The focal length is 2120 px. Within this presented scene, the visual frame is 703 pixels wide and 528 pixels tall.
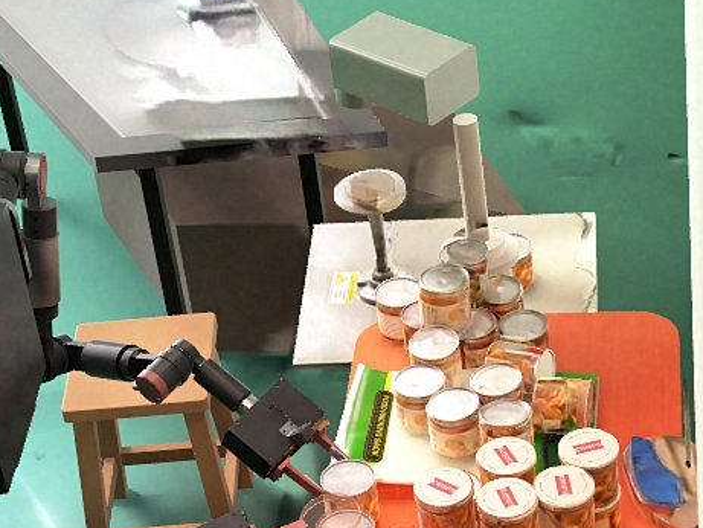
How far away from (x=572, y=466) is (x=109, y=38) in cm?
210.7

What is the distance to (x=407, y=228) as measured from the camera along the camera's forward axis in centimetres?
410.8

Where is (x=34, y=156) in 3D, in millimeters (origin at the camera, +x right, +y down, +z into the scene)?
(-489, -166, 3268)

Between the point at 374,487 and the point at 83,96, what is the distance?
167.2 cm

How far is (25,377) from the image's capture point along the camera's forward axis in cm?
309.3

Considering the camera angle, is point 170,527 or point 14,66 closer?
point 170,527

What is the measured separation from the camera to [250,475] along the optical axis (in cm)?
444.4

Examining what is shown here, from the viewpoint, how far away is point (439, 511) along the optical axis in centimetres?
300.5

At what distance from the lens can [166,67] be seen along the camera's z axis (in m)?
4.645

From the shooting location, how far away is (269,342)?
4821 mm

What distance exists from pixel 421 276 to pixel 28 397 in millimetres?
714

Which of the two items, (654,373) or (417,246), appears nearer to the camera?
(654,373)

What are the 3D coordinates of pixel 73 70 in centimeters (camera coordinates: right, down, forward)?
(-61.3, -42.6, 468.2)

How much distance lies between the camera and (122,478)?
4.436m

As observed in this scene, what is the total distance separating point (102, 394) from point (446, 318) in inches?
34.72

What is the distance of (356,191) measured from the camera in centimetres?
380.9

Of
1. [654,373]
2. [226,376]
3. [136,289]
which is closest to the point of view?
[226,376]
